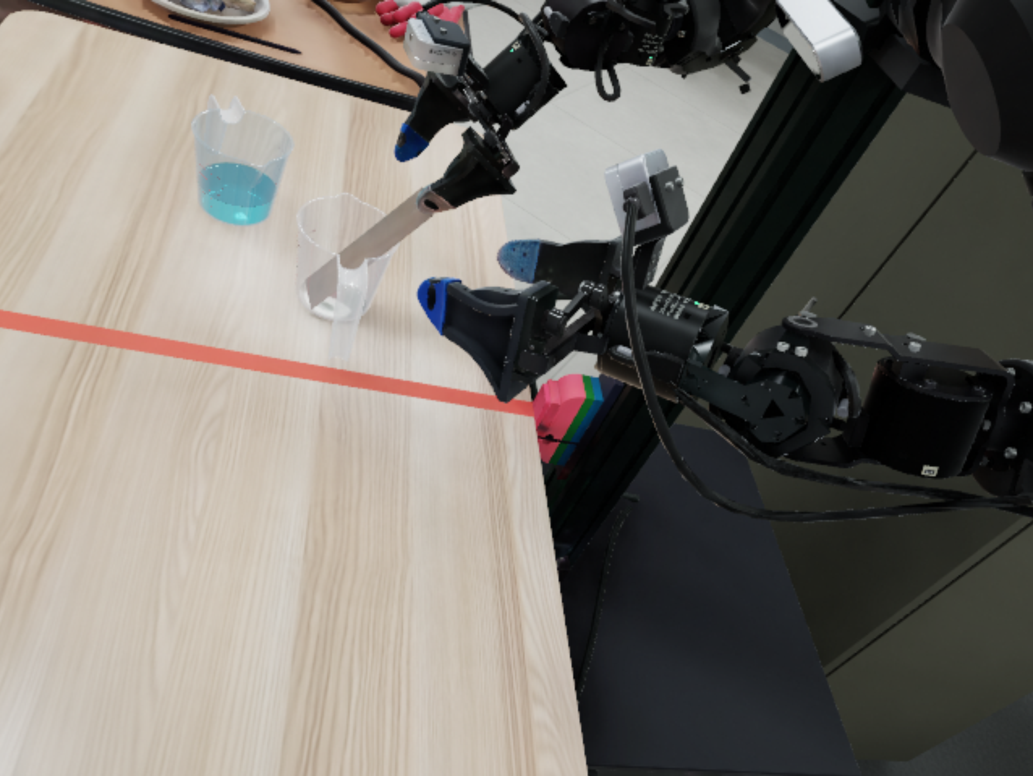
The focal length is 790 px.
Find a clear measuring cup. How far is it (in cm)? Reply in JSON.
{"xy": [225, 183], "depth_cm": 76.2}
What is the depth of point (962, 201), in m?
1.085
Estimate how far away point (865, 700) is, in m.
1.271
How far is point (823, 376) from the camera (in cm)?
39.4
